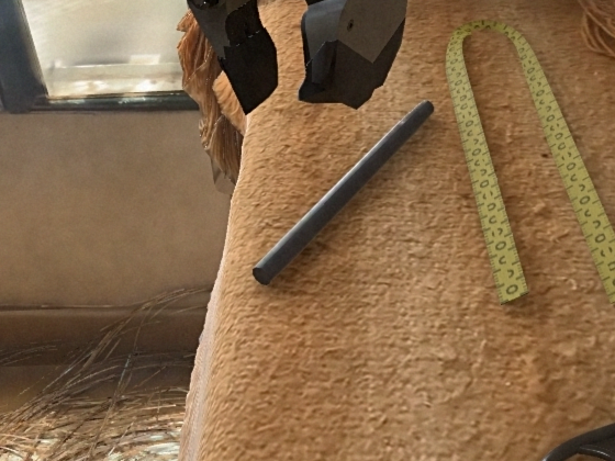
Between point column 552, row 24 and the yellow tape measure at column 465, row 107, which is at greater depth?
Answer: point column 552, row 24
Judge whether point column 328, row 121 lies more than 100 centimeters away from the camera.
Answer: no
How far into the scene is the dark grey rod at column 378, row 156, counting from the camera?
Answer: approx. 46.5 centimeters
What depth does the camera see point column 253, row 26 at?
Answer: approx. 33.2 centimeters
